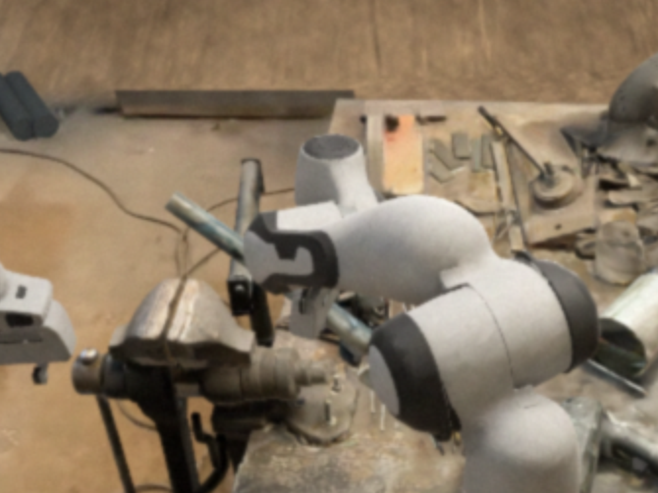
Is the spot at pixel (285, 385) less than 10ft out from the lens? Answer yes or no.

Yes.

Is it the spot at pixel (38, 448) or the spot at pixel (454, 144) that's farther from the camera?

Between the spot at pixel (38, 448) and the spot at pixel (454, 144), the object deeper in the scene is the spot at pixel (38, 448).

Say the depth of the spot at pixel (366, 411).

The estimated depth of the spot at pixel (366, 411) from the camera is 6.1ft.

